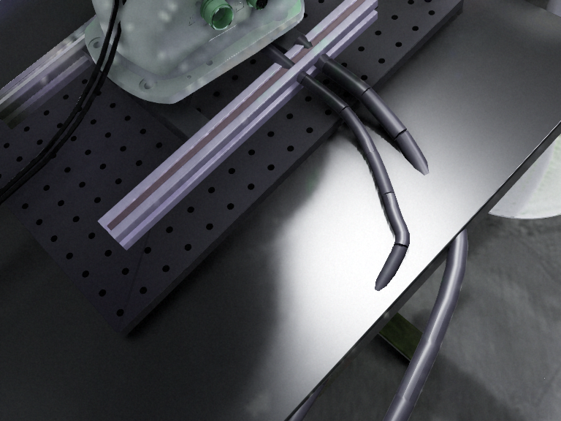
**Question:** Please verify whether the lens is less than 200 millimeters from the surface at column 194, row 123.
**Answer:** no

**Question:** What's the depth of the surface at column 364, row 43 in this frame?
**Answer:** ~529 millimeters

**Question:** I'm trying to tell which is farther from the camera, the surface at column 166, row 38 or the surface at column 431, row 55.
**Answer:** the surface at column 431, row 55

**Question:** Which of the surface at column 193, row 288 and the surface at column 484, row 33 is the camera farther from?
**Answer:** the surface at column 484, row 33

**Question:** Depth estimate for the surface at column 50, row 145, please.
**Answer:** ~490 millimeters

